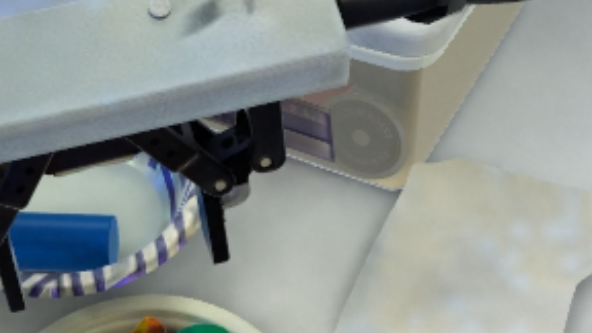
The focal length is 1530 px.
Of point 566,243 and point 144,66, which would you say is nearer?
point 144,66

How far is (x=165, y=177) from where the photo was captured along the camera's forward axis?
31.28 inches

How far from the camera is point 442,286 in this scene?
748 mm

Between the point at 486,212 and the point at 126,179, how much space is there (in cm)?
18.7

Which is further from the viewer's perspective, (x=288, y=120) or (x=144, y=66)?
(x=288, y=120)

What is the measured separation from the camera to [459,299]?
0.74m

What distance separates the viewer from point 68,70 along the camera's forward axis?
422mm

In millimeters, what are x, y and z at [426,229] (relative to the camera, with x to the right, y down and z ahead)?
(64, 31, 764)

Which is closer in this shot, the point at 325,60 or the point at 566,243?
the point at 325,60

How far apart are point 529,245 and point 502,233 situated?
0.58 inches

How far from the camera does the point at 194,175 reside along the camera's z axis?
1.846 feet

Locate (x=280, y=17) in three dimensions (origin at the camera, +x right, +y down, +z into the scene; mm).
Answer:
(-4, -42, 433)

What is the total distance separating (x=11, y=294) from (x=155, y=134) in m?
0.09

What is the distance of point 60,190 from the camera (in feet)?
2.63

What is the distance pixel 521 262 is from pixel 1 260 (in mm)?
286

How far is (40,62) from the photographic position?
0.42 meters

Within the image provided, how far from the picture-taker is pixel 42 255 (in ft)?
2.44
